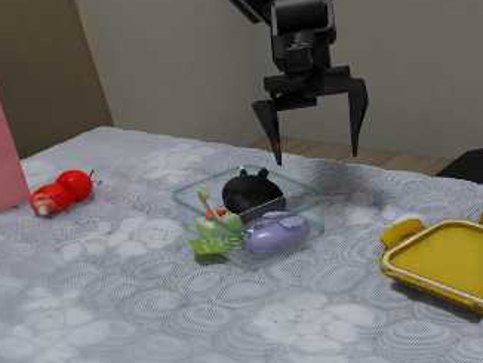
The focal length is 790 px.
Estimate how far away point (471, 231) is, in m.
0.91
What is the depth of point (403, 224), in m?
0.92
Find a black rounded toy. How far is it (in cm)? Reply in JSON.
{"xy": [246, 196], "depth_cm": 99.5}
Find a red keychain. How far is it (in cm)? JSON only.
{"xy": [80, 188], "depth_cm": 117.4}
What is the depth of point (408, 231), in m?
0.91
